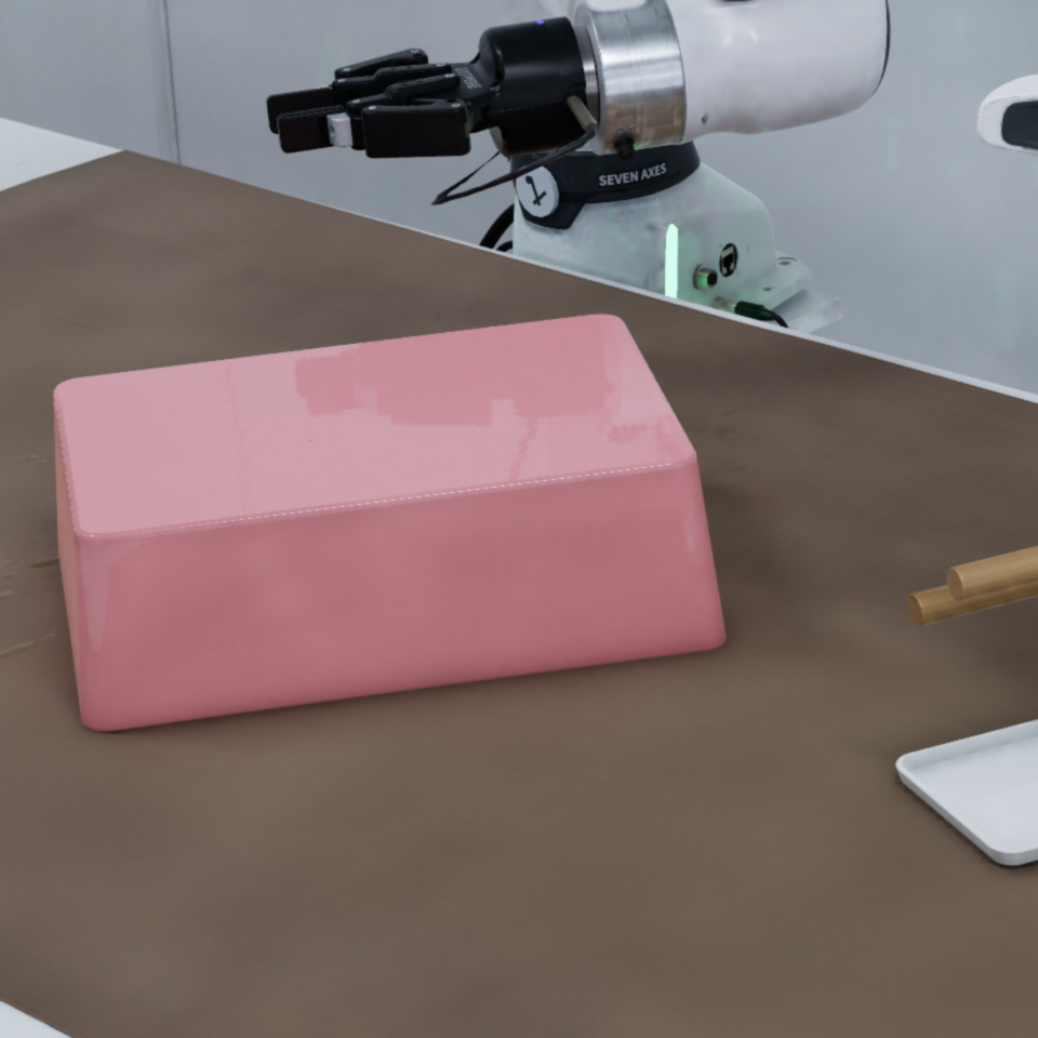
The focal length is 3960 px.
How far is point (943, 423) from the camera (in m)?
2.242
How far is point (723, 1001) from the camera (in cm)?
166.0
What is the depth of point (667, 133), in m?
2.261
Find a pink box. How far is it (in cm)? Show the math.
Location: (249, 598)
Edges: (59, 559), (699, 472)
Apparent size = √((699 − 59)² + (559 − 472)²) = 646 px
True size ≈ 31.4 cm
Distance = focal length × true size / apparent size = 3960 × 31.4 / 646 = 192.5 cm
